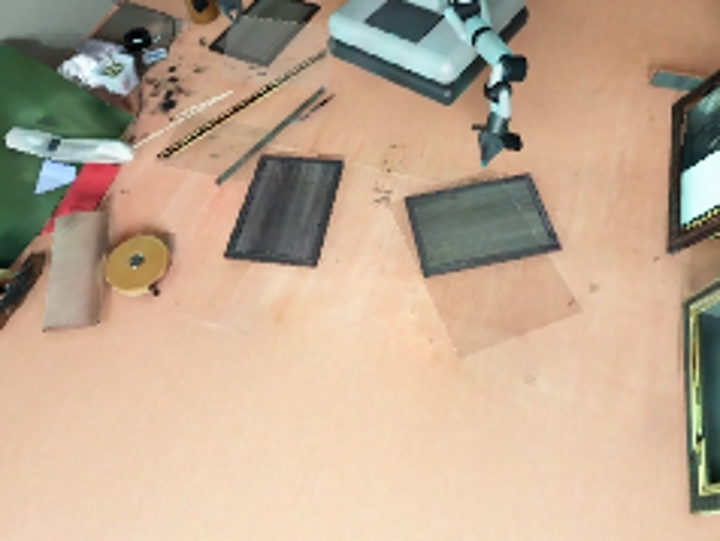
### please estimate depth for the clear glass sheet near (512, 273)
I need it in feet.
It's about 4.4 ft away.

### please estimate depth for the spot at (697, 448)
I need it in feet.
It's about 3.6 ft away.

### please estimate depth for the spot at (158, 61)
I need it in feet.
It's about 6.4 ft away.

### please estimate depth for the spot at (636, 340)
I need it in feet.
It's about 4.1 ft away.

### please estimate depth for the spot at (521, 92)
I need it in feet.
It's about 5.5 ft away.

### please estimate depth for the spot at (645, 143)
I need it in feet.
It's about 5.0 ft away.

